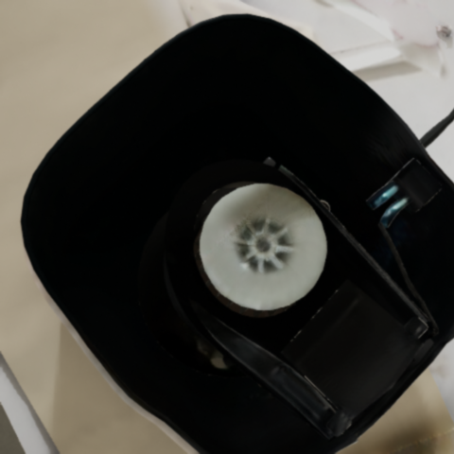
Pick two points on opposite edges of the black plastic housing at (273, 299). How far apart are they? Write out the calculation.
Physical size ≈ 8.1 cm
Endpoints: (220, 352), (346, 229)
Size in the image = √((346 − 220)² + (352 − 229)²) = 176 px
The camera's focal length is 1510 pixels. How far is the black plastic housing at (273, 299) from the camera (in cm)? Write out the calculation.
Depth = focal length × physical size ÷ size in the image = 1510 × 8.1 ÷ 176 = 69.5 cm
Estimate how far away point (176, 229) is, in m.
0.697
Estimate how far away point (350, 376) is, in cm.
69.1
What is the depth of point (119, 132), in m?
0.766
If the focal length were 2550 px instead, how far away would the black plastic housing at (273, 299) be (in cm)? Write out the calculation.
Depth = focal length × physical size ÷ size in the image = 2550 × 8.1 ÷ 176 = 117.4 cm
